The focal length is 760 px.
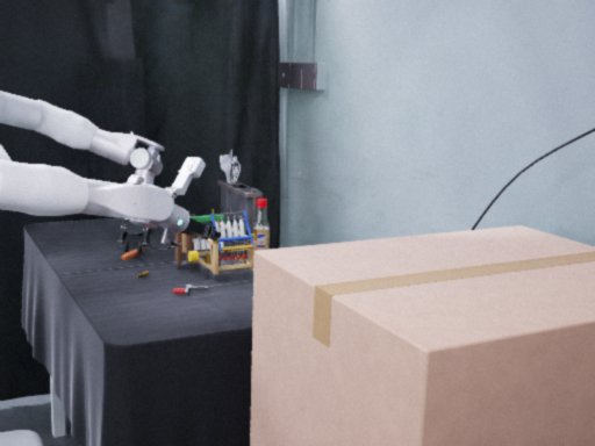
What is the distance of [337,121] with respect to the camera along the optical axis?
2378mm

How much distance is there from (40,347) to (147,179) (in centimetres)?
59.8

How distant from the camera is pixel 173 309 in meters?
1.73

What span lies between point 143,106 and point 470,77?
134.3cm

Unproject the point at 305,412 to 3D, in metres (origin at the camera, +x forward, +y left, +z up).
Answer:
(1.183, -0.012, -0.297)

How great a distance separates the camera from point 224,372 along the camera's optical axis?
161.5 centimetres

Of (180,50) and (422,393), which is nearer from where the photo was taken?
(422,393)

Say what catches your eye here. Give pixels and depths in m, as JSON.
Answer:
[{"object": "grey utensil holder", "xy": [259, 195], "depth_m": 2.249}]

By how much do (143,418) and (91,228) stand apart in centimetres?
107.9

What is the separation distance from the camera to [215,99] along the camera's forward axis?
9.035 ft

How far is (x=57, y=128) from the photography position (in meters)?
2.12

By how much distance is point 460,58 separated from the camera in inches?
73.11

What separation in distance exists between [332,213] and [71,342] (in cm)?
95.7

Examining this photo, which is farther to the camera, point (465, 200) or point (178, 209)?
point (465, 200)

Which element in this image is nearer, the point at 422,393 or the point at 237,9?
the point at 422,393

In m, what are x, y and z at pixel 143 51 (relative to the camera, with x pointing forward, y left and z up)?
(2.715, 0.553, 0.615)

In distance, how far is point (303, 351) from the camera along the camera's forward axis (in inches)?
46.14

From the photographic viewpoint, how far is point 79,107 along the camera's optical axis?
8.836 ft
